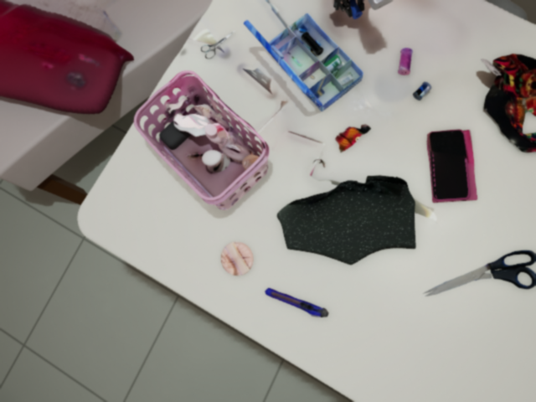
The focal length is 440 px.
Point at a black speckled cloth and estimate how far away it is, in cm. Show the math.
Pixel: (368, 226)
Endpoints: (284, 239), (415, 205)
Size in the image = √((415 - 284)² + (239 - 205)²) = 135 px
Actual size ≈ 26.7 cm
Distance = focal length · actual size / size in the image = 440 · 26.7 / 135 = 87.0 cm
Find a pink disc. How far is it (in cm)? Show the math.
Pixel: (235, 254)
Endpoints: (237, 241), (237, 275)
Size in the image = 275 - 241 = 34 px
Actual size ≈ 7.0 cm
Distance = focal length · actual size / size in the image = 440 · 7.0 / 34 = 90.6 cm
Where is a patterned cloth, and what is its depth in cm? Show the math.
Pixel: (511, 95)
Endpoints: (508, 55), (508, 139)
Size in the image = 139 - 55 = 84 px
Actual size ≈ 18.2 cm
Distance = focal length · actual size / size in the image = 440 · 18.2 / 84 = 95.3 cm
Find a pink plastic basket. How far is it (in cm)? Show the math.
Pixel: (193, 94)
Endpoints: (156, 92), (252, 188)
Size in the image = √((252 - 156)² + (188 - 92)²) = 136 px
Actual size ≈ 27.0 cm
Distance = focal length · actual size / size in the image = 440 · 27.0 / 136 = 87.4 cm
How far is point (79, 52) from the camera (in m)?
1.263
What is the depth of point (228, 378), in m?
1.600
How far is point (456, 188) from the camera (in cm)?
89.2
